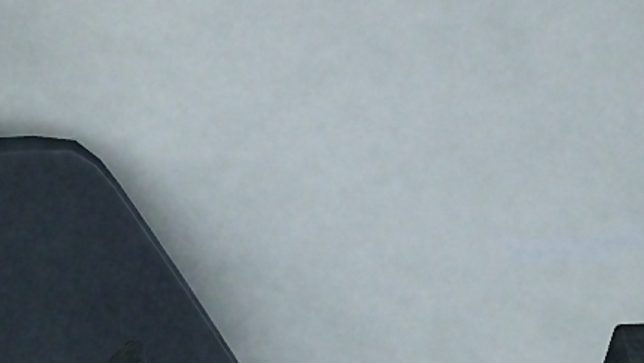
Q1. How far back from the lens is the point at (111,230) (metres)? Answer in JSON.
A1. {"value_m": 0.202}

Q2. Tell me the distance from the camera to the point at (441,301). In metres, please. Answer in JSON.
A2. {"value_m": 0.227}

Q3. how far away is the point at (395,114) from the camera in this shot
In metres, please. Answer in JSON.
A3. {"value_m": 0.193}

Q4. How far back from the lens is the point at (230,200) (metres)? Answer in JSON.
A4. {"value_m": 0.208}

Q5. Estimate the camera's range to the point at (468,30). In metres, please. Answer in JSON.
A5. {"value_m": 0.180}

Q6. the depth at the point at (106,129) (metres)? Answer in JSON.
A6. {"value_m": 0.197}

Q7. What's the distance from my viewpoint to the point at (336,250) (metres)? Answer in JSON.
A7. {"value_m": 0.217}

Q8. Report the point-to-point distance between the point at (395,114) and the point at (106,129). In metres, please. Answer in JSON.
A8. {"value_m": 0.054}

